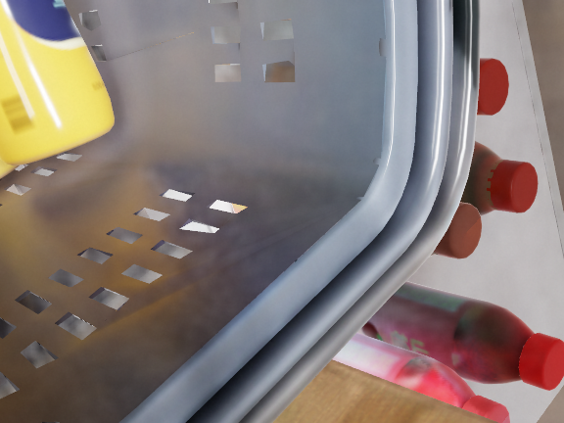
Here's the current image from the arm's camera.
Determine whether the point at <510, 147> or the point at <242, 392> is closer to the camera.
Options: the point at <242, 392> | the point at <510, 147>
the point at <242, 392>
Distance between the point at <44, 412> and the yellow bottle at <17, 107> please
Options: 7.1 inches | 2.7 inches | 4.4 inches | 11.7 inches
7.1 inches
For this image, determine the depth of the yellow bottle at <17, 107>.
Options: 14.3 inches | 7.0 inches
14.3 inches
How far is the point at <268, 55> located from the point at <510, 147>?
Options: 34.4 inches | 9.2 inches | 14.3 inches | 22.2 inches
22.2 inches
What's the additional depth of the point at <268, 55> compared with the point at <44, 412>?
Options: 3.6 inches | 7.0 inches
3.6 inches
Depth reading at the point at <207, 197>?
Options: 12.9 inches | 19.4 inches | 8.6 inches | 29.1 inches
12.9 inches
